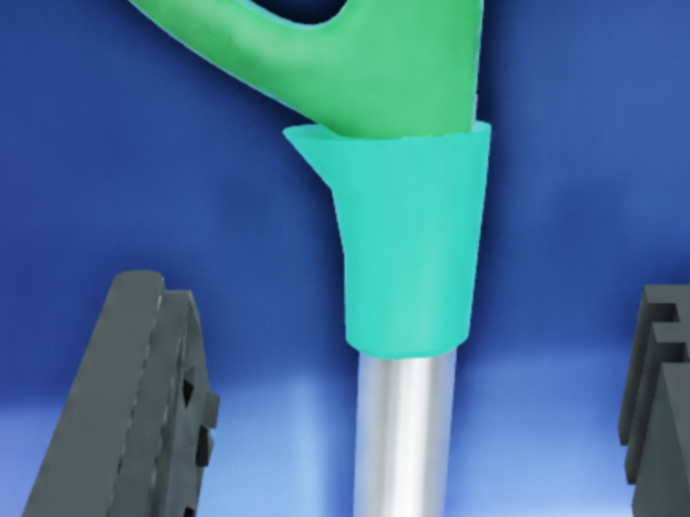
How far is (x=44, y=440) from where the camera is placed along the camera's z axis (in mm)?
114

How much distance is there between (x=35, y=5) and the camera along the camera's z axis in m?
0.104

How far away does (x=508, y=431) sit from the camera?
0.111 m

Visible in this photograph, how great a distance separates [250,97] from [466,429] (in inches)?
1.50

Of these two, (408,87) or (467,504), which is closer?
(408,87)

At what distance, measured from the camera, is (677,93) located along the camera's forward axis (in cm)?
10.3

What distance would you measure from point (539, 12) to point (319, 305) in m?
0.034

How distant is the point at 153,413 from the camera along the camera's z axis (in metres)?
0.076

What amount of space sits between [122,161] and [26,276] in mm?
15

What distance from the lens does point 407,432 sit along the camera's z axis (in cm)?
10.1

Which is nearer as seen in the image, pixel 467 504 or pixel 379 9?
pixel 379 9

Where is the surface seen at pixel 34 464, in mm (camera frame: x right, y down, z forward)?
(-31, 20, 114)

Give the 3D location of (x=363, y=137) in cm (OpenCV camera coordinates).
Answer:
(0.2, -1.0, 9.4)

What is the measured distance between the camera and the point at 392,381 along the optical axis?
3.92 inches

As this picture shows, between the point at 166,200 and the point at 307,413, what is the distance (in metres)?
0.025

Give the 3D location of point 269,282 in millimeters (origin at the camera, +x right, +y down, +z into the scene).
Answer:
(-7, 2, 109)

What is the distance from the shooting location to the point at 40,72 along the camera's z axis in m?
0.105

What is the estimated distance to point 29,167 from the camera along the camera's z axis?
0.352 ft

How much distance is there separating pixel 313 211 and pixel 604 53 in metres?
0.030
